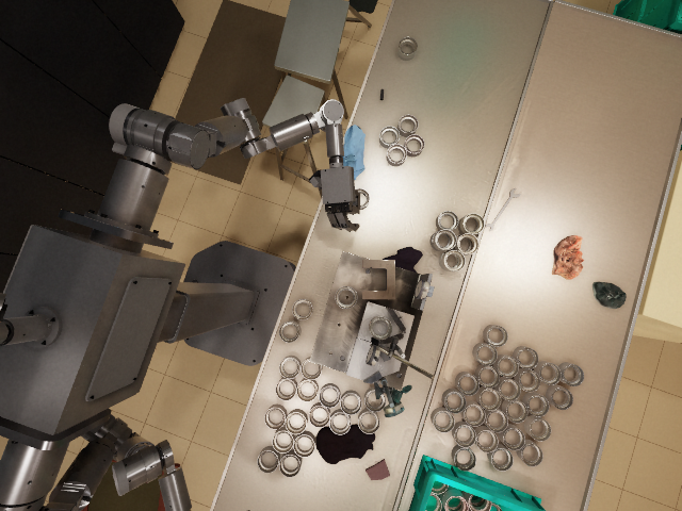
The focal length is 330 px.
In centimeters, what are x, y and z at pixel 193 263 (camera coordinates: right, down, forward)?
(-69.5, 3.8, 155.4)

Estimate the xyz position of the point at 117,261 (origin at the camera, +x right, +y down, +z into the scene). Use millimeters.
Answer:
(-382, 10, 565)

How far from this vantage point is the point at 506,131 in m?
1.190

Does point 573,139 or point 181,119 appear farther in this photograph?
point 181,119

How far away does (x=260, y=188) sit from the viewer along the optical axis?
2002 mm

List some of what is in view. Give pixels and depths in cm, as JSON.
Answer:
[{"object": "green plastic crate", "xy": [491, 492], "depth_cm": 97.9}, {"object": "grey flat-topped furniture", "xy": [314, 53], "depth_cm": 154.7}, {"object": "steel fixture base plate", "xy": [344, 358], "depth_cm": 104.5}]

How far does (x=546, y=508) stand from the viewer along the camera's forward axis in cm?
106.4

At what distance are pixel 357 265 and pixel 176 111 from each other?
1.742 meters

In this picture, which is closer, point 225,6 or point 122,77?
point 122,77

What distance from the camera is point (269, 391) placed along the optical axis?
111.8cm

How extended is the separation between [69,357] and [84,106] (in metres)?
1.603

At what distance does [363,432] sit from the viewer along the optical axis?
3.555 feet

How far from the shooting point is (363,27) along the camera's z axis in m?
2.092

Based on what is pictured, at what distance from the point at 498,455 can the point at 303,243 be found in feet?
4.471

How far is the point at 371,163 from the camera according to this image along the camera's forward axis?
1189mm

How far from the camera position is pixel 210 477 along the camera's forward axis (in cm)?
184.6

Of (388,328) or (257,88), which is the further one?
(257,88)

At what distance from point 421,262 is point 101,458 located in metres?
1.035
